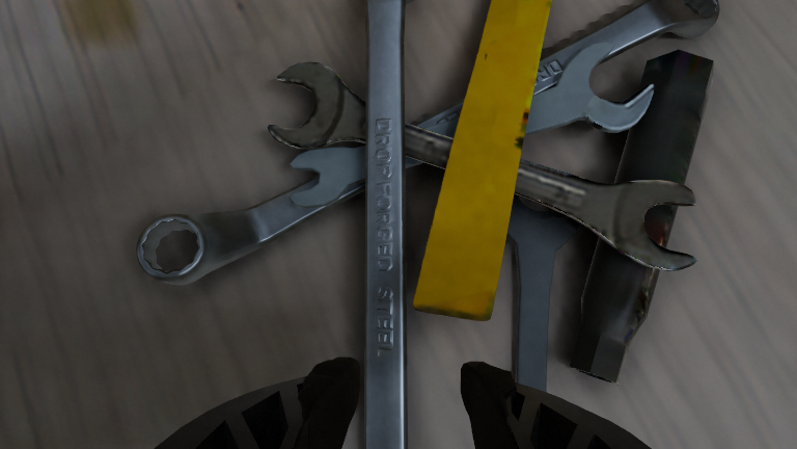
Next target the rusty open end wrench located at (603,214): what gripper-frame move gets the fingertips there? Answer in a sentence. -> Move the gripper 0.065 meters to the right, 0.034 meters up and 0.053 meters forward.
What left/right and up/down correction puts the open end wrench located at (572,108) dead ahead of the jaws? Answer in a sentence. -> Move 0.061 meters to the right and 0.069 meters up to align with the open end wrench located at (572,108).
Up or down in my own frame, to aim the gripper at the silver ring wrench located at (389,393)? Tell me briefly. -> Move the gripper down.
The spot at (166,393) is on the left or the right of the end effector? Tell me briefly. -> Left, that's it.
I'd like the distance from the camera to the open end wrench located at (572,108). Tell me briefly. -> That's 0.178 meters.
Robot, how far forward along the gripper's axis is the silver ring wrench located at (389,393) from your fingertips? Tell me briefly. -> I'd say 0.043 meters.
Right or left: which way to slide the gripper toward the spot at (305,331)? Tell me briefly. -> Should be left.
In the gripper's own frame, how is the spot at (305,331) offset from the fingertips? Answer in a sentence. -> Move 0.035 meters to the left, 0.010 meters down and 0.062 meters forward.
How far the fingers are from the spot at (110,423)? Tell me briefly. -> Close to 0.120 meters.
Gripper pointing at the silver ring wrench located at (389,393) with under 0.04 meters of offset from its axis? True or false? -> True
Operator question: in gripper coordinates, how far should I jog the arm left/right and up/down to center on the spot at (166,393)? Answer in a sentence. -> The gripper should go 0.084 meters to the left and 0.030 meters down.
